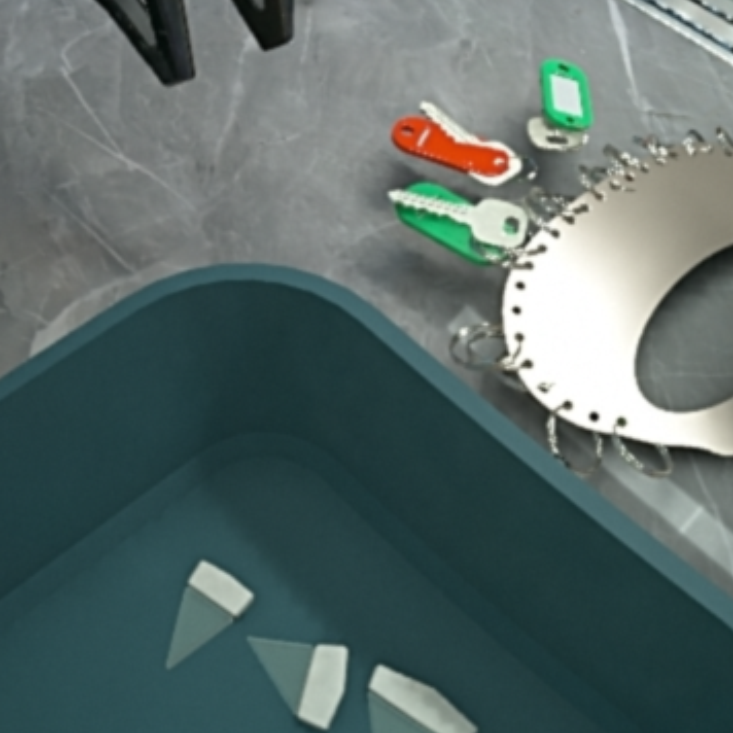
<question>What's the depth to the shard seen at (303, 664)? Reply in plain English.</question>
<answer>Approximately 222 millimeters.</answer>
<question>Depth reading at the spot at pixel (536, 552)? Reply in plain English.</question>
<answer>I'd say 202 millimeters.</answer>
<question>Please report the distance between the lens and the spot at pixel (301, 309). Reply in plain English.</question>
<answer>Maybe 222 millimeters.</answer>
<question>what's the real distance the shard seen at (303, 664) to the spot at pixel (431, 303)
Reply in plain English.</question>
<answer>Around 142 millimeters.</answer>
